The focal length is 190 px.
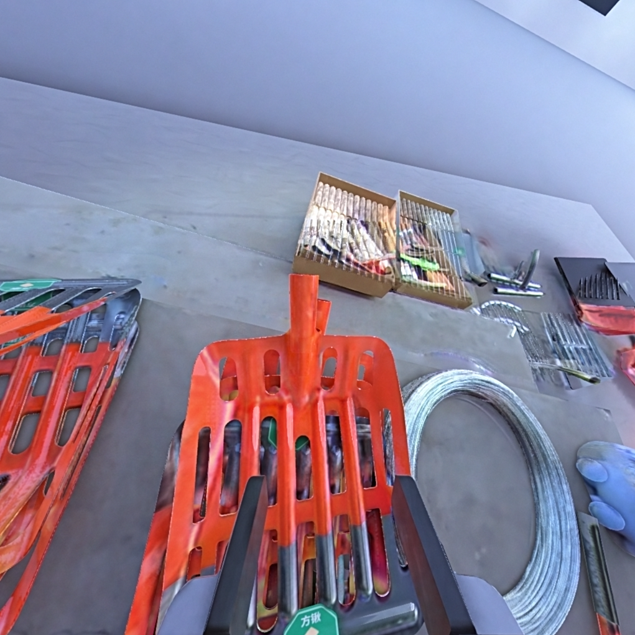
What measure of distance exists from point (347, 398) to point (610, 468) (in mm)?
642

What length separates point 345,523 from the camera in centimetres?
29.0

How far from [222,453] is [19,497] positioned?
24.3 cm

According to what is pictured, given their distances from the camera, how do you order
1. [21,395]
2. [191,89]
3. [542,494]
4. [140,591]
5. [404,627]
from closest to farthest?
[140,591]
[404,627]
[21,395]
[542,494]
[191,89]

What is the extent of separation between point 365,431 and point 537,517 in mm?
444

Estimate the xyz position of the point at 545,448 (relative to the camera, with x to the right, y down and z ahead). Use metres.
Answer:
(0.504, 0.292, 0.418)

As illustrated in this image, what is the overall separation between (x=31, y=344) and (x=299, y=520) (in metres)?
0.500

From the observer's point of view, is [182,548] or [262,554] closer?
[182,548]

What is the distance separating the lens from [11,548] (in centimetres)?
21.0

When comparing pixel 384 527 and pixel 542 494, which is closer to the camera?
pixel 384 527

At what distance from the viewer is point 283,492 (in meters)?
0.264

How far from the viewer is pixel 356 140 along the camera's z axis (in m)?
1.396

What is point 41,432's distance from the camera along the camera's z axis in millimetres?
279

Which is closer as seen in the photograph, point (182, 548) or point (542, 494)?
point (182, 548)

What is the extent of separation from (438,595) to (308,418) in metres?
0.268

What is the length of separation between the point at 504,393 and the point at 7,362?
0.933 m

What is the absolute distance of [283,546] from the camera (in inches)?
9.73

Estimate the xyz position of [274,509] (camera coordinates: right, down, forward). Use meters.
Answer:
(-0.057, 0.264, 0.260)

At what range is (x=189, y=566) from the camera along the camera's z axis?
0.248m

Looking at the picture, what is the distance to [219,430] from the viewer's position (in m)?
0.268

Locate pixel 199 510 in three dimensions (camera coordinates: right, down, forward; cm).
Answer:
(-16.0, 26.7, 26.2)

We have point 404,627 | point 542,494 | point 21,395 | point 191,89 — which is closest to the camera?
point 404,627

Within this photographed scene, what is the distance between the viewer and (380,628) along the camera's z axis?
0.237m
